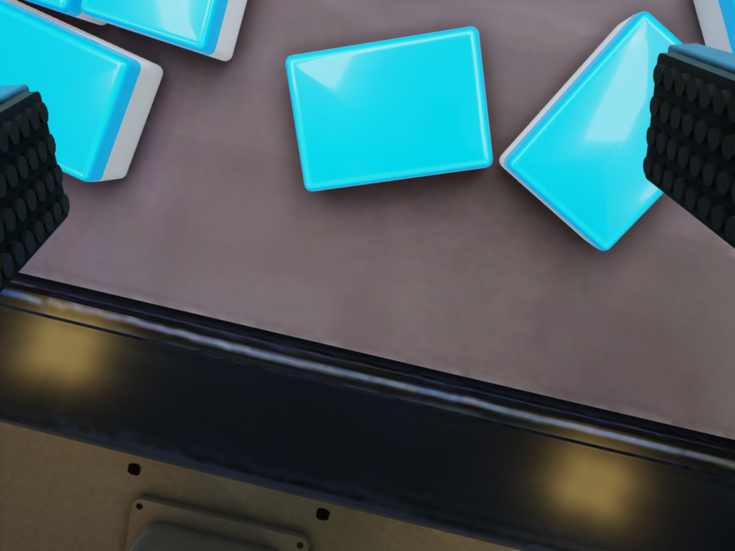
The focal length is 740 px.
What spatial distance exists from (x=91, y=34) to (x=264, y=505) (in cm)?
57.3

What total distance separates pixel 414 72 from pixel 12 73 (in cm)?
10.9

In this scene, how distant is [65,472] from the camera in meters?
0.727

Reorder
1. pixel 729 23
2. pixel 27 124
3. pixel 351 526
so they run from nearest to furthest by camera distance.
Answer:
1. pixel 27 124
2. pixel 729 23
3. pixel 351 526

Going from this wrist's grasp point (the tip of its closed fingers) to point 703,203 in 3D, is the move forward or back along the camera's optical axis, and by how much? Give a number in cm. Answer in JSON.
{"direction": "back", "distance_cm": 3.1}

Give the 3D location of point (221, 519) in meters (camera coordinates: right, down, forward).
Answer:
(-0.139, 0.232, 0.706)

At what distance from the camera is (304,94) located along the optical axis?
0.638 ft

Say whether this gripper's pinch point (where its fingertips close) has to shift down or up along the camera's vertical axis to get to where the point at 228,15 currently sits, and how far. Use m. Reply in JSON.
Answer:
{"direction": "up", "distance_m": 0.042}

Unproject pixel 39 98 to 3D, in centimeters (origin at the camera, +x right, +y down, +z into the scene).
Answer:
(-5.0, -2.7, 11.2)

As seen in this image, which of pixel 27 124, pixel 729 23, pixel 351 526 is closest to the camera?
pixel 27 124

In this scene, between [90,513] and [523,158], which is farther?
[90,513]

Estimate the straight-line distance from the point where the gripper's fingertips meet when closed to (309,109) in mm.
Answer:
65

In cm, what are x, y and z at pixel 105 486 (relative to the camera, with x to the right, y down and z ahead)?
(-25.6, 20.6, 72.6)

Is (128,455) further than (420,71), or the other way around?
(128,455)

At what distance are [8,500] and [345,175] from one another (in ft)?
2.274

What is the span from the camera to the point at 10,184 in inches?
3.86

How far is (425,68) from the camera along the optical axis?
0.190 m

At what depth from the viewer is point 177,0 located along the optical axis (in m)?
0.193

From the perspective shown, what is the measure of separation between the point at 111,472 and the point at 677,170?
2.328 feet

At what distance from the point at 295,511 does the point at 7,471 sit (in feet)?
0.948

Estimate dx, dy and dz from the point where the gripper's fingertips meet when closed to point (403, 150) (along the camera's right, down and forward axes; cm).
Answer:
(1.2, -0.4, 6.2)

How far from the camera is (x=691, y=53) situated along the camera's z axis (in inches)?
4.27

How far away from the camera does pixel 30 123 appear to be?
4.18 inches

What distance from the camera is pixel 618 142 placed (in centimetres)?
18.9

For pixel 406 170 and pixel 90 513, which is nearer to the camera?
pixel 406 170

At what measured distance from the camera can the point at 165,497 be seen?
2.366 ft
